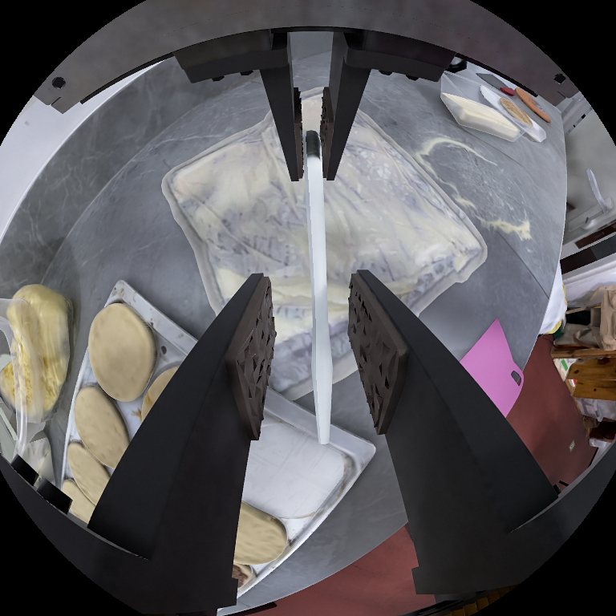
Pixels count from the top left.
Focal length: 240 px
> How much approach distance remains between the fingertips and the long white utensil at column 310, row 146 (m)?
The forward offset of the long white utensil at column 310, row 146 from the gripper's fingertips along the gripper's pointing direction is 0.046 m.
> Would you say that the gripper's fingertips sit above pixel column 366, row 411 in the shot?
Yes.
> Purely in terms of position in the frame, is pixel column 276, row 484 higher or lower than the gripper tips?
Pixel column 276, row 484 is lower in the frame.
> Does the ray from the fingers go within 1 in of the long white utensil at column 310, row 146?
no
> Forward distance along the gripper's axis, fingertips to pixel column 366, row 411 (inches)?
Along the gripper's pointing direction, pixel column 366, row 411 lies ahead of the fingertips by 2.4 in.
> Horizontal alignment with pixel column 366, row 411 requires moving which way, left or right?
Horizontally, pixel column 366, row 411 is offset from the gripper to the right.
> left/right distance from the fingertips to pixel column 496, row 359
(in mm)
The lateral move that lines the hand up with pixel column 496, row 359 is 201 mm right.
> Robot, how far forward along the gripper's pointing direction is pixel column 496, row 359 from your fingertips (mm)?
The along-axis distance from the fingertips to pixel column 496, row 359 works out to 75 mm.
